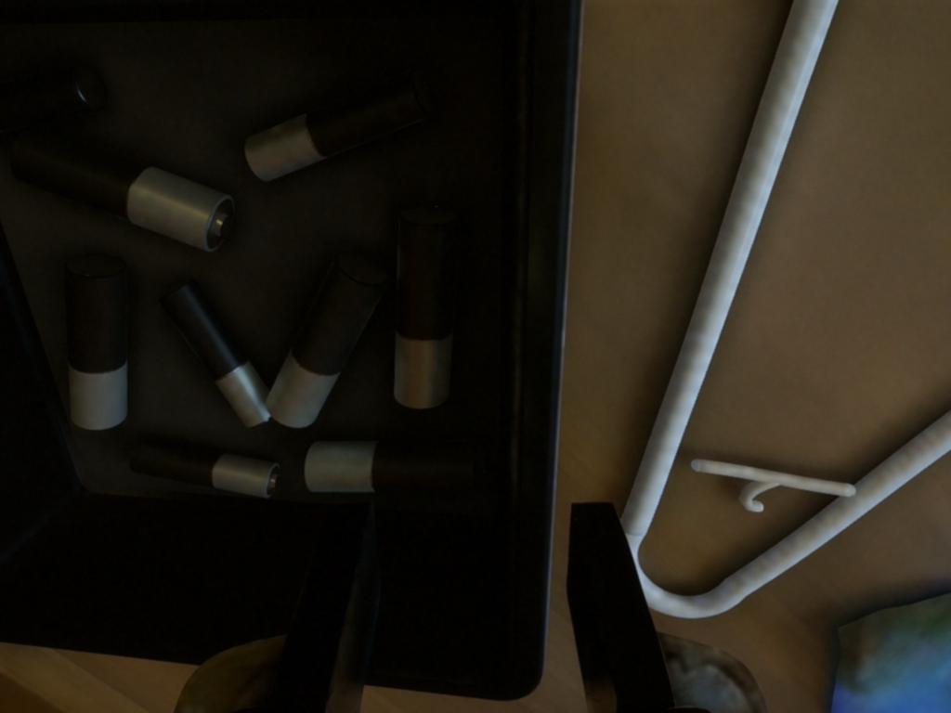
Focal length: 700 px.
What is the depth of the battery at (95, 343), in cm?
20.3
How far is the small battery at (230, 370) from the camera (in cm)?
18.4
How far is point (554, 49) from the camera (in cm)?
10.5
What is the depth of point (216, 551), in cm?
21.0
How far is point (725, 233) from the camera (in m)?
0.157
